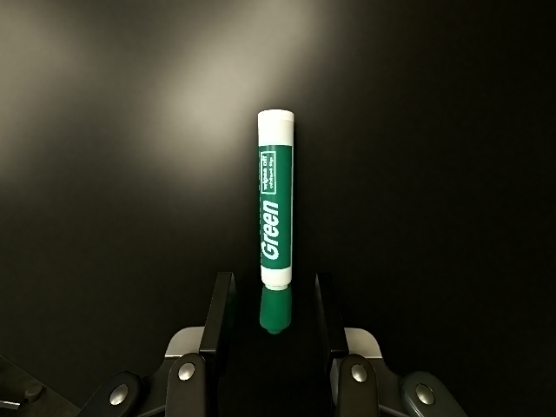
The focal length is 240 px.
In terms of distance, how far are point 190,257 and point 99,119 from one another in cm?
9.3

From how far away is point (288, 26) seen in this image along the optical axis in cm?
12.6

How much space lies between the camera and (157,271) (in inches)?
5.74

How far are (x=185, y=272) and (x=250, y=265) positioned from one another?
0.040 metres

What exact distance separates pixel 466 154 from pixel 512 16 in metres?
0.072

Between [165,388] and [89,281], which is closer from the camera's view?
[165,388]

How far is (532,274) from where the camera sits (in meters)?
0.145

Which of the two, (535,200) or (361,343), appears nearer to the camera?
(361,343)

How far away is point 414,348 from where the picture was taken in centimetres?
15.3

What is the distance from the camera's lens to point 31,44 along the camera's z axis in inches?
5.03

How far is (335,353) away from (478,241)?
0.119 meters

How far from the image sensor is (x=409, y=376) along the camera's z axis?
0.076 metres

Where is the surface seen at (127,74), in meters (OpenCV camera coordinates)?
(-0.082, -0.073, 0.130)

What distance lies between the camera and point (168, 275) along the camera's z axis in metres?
0.146

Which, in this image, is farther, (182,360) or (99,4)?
(99,4)

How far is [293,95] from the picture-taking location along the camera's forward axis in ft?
0.429

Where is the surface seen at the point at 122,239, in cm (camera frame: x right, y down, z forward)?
(-9.4, 1.9, 14.3)
